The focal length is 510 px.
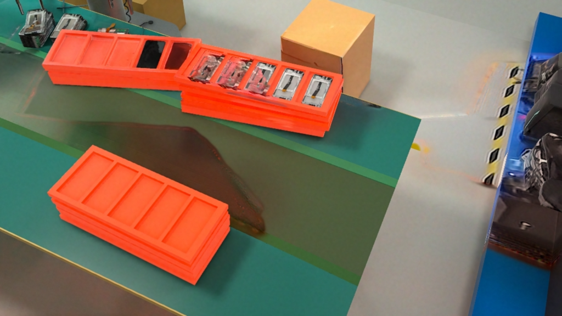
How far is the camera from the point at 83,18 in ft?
7.063

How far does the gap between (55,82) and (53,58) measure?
91 millimetres

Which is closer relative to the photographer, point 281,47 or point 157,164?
point 157,164

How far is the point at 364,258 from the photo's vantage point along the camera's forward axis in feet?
5.024

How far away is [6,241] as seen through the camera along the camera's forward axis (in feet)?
7.755

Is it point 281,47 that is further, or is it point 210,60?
point 281,47

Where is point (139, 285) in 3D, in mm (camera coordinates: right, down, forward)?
(-403, 363, 1456)

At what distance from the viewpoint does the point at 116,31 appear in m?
2.110

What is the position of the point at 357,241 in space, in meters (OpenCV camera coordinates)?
(0.235, 0.256, 1.568)

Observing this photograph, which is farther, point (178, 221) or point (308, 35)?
point (308, 35)

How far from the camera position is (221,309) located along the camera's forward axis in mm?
1419

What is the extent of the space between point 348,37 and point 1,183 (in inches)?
66.97

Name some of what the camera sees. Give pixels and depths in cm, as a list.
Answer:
- tray (128,248): 150.3 cm
- phone component (313,90): 172.2 cm

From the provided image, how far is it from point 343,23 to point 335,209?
134.3cm

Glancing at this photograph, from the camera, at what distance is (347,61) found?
100.94 inches

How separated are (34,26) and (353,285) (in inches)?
63.36

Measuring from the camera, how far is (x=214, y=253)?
1524 mm

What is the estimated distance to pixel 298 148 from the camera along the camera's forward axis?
5.863 ft
